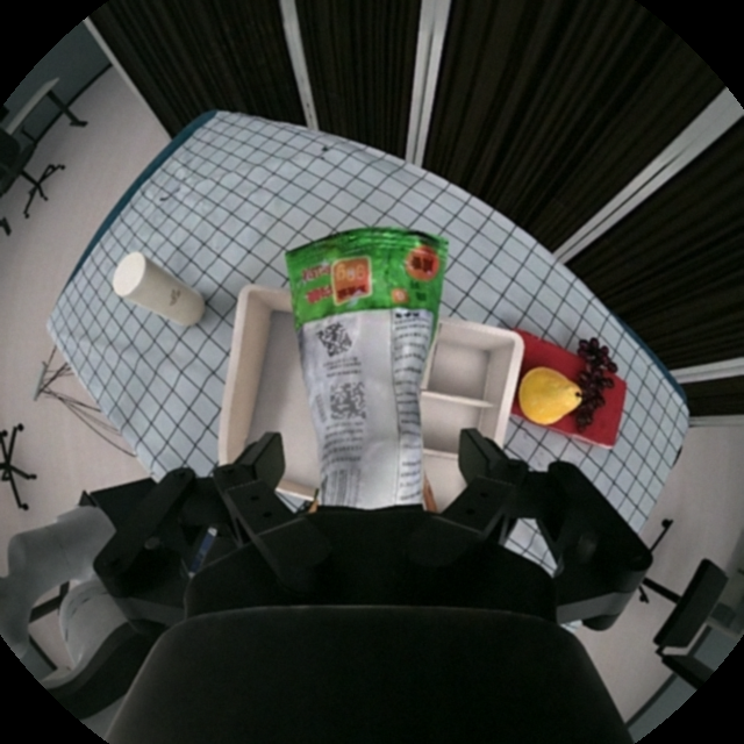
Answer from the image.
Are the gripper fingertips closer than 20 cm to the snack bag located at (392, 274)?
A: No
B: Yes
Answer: B
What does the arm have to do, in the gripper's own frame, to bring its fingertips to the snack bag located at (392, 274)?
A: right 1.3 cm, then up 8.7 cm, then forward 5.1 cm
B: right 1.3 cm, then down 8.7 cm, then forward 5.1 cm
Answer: A
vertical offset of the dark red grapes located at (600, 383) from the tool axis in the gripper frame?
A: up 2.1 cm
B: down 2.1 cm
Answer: B
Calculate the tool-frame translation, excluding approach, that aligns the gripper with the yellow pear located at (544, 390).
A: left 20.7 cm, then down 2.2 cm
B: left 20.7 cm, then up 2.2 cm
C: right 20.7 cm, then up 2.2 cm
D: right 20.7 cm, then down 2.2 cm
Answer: D
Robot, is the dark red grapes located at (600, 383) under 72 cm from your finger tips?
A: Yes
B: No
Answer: A
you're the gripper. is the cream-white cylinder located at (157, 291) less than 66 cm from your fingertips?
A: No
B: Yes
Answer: B
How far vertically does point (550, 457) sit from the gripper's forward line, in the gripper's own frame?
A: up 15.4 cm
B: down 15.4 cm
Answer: B
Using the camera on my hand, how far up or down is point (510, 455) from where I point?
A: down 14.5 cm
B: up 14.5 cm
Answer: A
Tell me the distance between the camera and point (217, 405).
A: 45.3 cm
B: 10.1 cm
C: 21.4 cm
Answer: A
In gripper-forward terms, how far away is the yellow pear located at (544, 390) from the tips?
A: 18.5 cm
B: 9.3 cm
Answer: A
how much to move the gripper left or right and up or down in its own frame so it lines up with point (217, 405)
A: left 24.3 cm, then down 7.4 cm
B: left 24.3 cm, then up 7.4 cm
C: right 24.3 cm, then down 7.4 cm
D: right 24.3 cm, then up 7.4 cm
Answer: A
